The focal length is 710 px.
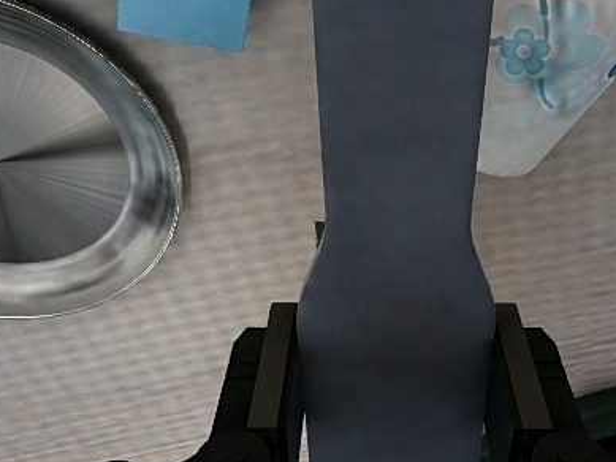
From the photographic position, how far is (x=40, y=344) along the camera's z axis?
331 mm

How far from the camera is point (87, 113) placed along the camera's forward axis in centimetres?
26.2

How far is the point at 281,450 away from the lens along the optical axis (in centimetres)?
12.3

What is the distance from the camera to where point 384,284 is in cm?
12.8

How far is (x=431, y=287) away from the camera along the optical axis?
0.418 ft

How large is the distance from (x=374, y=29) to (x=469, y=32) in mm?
13

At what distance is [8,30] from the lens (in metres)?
0.242

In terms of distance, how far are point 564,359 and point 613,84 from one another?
0.156m

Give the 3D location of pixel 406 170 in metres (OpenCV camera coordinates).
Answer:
(0.016, -0.010, 0.112)

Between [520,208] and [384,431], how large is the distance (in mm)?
176

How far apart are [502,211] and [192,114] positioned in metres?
0.134

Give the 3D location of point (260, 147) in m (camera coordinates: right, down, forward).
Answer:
(-0.018, -0.032, 0.275)

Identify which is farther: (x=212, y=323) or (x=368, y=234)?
(x=212, y=323)

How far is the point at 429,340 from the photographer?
13.5cm

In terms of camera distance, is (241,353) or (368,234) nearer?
(368,234)

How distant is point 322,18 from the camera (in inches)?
3.87

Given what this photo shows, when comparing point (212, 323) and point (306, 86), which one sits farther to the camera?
point (212, 323)
